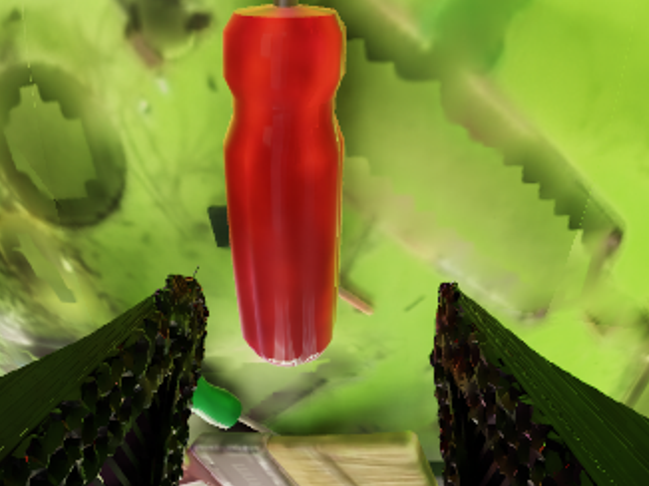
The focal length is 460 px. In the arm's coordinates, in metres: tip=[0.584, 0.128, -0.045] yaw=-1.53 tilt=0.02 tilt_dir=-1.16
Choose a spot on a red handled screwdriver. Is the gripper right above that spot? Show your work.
Red handled screwdriver: pixel (301, 251)
Where the gripper would land: (320, 243)
Error right in the image ≈ -0.004 m
Error up in the image ≈ -0.003 m
Image right, in the arm's axes = (cos(yaw), sin(yaw)) = (cos(-1.53), sin(-1.53)) = (0.041, -0.999)
Image up, in the arm's axes = (-sin(yaw), cos(yaw)) = (0.999, 0.041)
Move = error right * image right + error up * image up = -0.004 * (0.041, -0.999) + (-0.003) * (0.999, 0.041) = (-0.003, 0.004) m
New position = tip + move = (0.584, 0.128) + (-0.003, 0.004) = (0.581, 0.132) m
Length of the move = sqrt((-0.003)^2 + 0.004^2) = 0.005 m
Lined up (within 0.02 m)? 0.005 < 0.02, so yes
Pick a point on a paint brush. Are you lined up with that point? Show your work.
Paint brush: pixel (323, 457)
Where the gripper would land: (320, 243)
Error right in the image ≈ 0.002 m
Error up in the image ≈ -0.121 m
Image right, in the arm's axes = (cos(yaw), sin(yaw)) = (cos(-1.53), sin(-1.53)) = (0.041, -0.999)
Image up, in the arm's axes = (-sin(yaw), cos(yaw)) = (0.999, 0.041)
Move = error right * image right + error up * image up = 0.002 * (0.041, -0.999) + (-0.121) * (0.999, 0.041) = (-0.121, -0.007) m
New position = tip + move = (0.584, 0.128) + (-0.121, -0.007) = (0.463, 0.121) m
Length of the move = sqrt((-0.121)^2 + (-0.007)^2) = 0.121 m
Lined up (within 0.02 m)? 0.121 >= 0.02, so no
